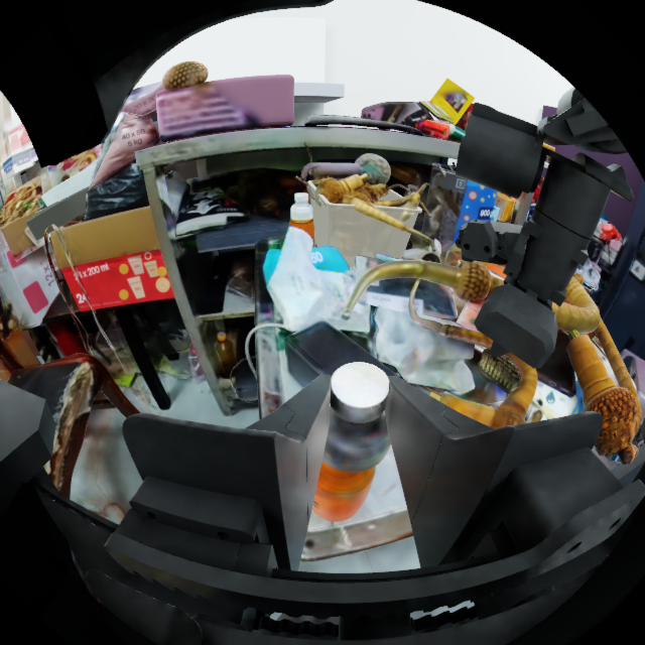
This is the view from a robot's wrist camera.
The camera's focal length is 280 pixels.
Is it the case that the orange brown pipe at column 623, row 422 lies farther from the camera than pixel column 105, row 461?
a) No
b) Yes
a
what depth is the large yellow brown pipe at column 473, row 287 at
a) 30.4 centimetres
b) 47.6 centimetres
a
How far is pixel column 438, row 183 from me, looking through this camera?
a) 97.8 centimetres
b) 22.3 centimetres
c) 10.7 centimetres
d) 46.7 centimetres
d
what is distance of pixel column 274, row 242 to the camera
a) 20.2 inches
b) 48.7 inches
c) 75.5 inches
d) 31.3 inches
a
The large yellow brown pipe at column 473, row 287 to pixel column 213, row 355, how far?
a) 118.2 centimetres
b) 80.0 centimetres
b
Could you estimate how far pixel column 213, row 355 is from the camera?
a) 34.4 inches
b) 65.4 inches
a
